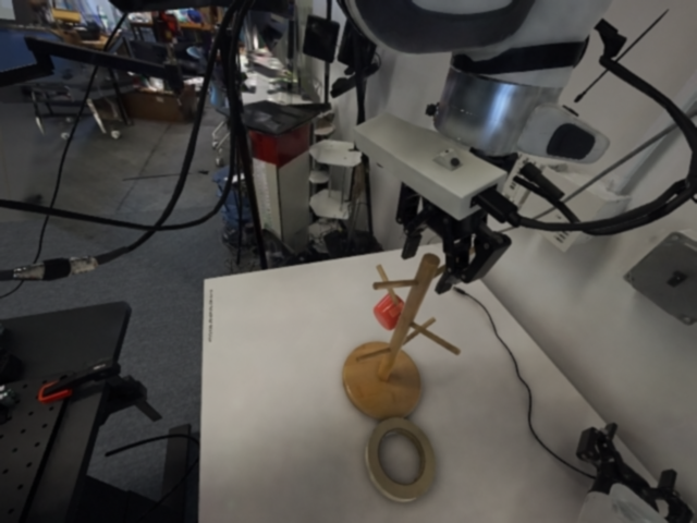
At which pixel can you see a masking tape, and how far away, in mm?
(384, 488), 444 mm

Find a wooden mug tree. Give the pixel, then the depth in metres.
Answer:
(386, 391), 0.565 metres

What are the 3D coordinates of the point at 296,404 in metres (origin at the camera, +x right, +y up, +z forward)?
(-0.099, -0.275, 0.543)

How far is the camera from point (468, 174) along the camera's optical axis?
0.183 m

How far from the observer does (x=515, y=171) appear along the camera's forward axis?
62.3cm

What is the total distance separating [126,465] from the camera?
40.24 inches

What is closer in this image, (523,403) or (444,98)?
(444,98)

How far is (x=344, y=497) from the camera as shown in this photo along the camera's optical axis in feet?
1.480

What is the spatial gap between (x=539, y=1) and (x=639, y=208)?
0.438 ft

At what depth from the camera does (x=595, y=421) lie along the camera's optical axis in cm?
58.0

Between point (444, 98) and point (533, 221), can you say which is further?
point (444, 98)

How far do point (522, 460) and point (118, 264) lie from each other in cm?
209.2

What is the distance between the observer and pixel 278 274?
2.564 ft

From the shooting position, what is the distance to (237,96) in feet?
2.309

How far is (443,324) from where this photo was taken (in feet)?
2.353

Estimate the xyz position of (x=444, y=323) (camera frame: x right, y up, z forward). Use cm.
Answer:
(24.5, -15.6, 72.0)

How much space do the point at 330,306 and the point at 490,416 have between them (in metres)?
0.413

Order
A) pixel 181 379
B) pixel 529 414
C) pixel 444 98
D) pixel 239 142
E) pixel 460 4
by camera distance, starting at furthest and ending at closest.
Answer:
pixel 181 379
pixel 239 142
pixel 529 414
pixel 444 98
pixel 460 4

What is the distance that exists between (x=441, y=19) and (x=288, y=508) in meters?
0.601
